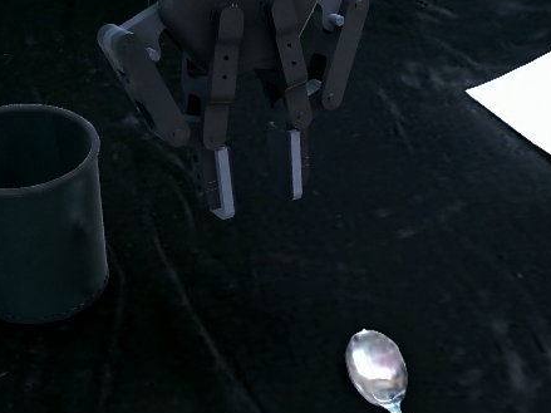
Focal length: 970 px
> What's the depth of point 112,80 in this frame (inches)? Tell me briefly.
It's roughly 31.2 in from the lens.
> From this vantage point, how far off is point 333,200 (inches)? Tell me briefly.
Looks like 26.4 in.
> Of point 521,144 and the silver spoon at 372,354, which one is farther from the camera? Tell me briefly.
Point 521,144 sits farther back.
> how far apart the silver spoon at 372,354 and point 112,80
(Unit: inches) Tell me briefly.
About 14.3 in.
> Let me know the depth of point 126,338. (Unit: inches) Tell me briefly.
It's 22.0 in away.
